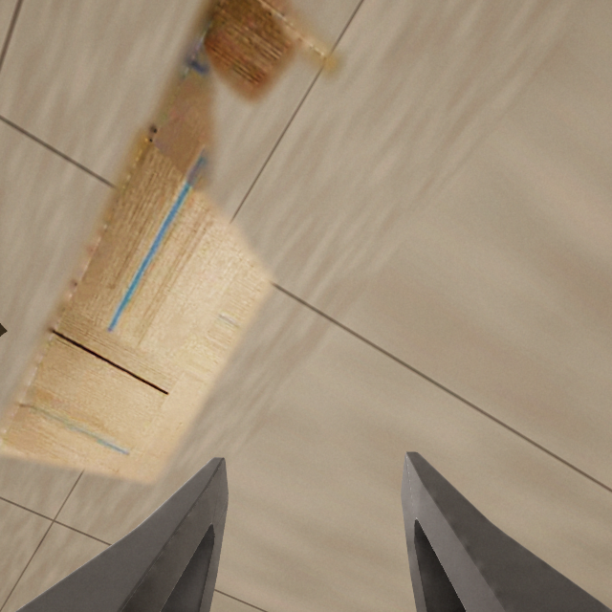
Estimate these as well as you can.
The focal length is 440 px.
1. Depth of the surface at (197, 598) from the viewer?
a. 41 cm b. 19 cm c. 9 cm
c
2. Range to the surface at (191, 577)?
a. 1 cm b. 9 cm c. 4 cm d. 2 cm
b
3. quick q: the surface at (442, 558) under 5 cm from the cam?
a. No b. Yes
a
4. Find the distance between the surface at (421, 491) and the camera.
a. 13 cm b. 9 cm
b
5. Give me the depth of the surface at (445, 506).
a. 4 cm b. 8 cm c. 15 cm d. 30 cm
b
